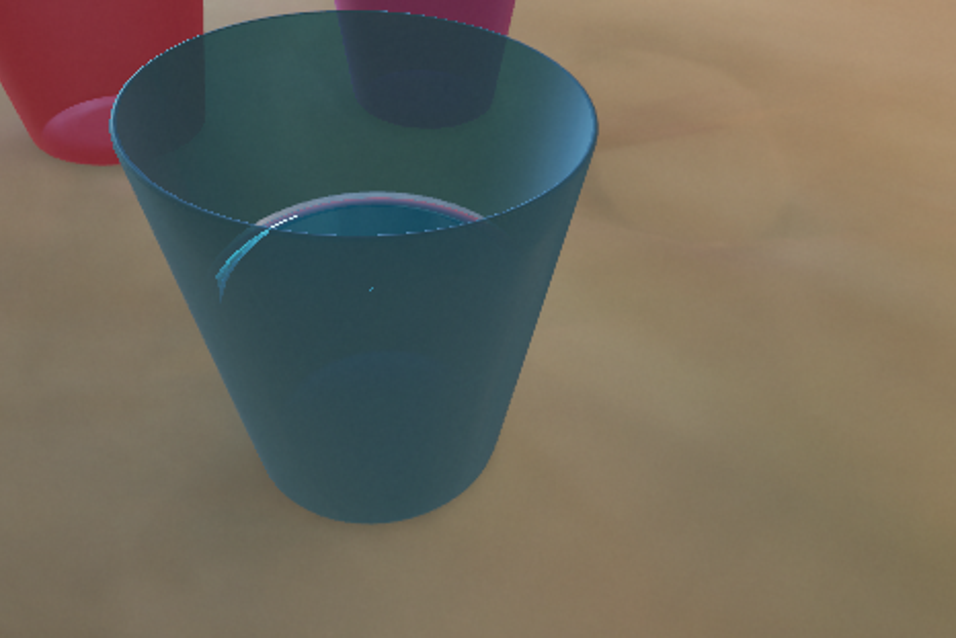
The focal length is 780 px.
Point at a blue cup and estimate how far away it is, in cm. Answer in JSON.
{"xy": [394, 288], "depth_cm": 10.6}
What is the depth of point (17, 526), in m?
0.152
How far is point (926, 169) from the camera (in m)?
0.301
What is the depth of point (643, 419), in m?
0.189
